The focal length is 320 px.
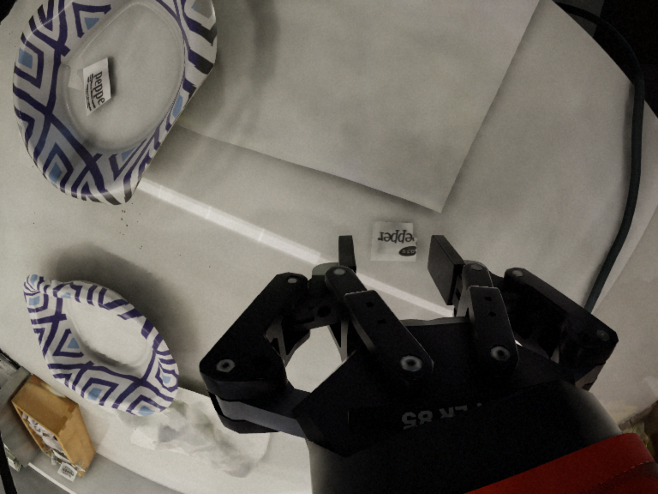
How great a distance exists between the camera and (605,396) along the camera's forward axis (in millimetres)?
267

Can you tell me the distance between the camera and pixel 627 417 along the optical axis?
304 mm

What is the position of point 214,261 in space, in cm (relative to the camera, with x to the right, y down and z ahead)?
(-7.5, 0.9, 19.6)

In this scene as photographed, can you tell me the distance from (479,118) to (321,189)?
3.90 inches

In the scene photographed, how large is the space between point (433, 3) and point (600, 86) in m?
0.128

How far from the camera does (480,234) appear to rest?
183mm

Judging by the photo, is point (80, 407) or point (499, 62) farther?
point (80, 407)

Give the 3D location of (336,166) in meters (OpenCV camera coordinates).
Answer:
(0.004, -0.043, 0.164)

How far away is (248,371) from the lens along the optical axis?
0.076m

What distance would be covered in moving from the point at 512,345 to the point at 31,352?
49.1cm

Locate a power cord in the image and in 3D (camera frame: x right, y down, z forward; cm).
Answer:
[627,213], at (22.9, -2.5, 16.3)

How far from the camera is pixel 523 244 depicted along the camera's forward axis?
0.606ft

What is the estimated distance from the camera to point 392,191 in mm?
165

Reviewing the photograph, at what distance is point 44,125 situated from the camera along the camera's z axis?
13.4cm

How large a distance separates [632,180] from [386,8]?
0.207 m

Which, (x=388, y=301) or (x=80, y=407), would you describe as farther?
(x=80, y=407)

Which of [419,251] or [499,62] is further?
[419,251]

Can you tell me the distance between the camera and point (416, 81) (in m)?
0.147

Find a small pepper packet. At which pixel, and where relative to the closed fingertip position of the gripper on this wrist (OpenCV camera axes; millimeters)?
[396,234], offset (6, -10, 10)

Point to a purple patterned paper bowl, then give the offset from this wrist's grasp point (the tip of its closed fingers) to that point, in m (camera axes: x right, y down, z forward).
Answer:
(80, 321), offset (-0.264, 0.067, 0.052)
